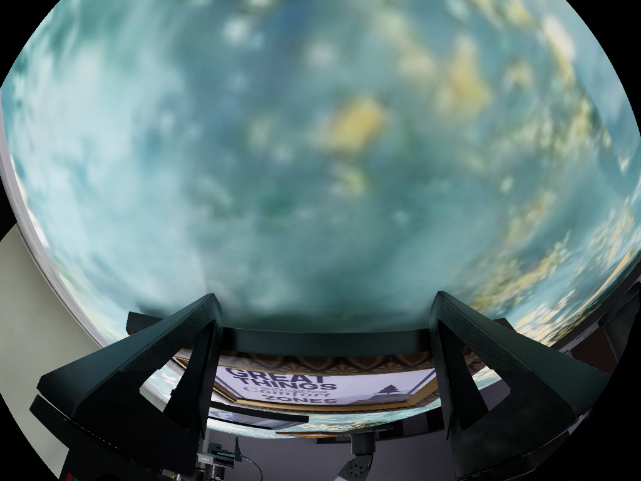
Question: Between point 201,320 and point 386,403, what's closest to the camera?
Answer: Point 201,320.

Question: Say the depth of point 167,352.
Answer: About 2.4 inches.

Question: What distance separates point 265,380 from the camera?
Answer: About 5.3 inches.

